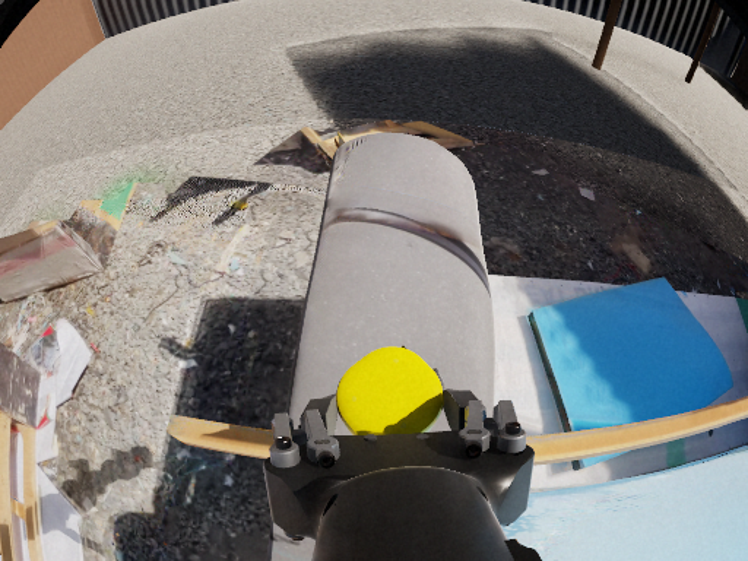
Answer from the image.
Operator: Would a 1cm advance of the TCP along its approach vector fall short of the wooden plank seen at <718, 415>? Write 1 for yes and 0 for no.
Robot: 1
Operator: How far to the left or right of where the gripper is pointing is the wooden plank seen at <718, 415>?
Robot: Maybe 37.9cm right.
